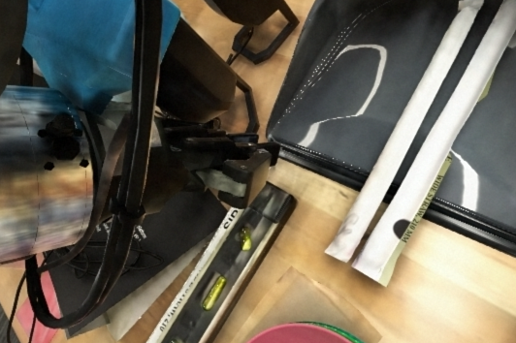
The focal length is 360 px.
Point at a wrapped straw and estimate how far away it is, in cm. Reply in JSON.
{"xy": [351, 228], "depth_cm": 26.2}
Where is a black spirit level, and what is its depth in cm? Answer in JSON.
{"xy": [195, 321], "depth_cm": 30.6}
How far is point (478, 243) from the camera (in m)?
0.247
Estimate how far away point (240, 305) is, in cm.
30.9
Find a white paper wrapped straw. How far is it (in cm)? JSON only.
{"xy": [384, 252], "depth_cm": 25.0}
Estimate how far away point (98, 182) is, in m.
0.187
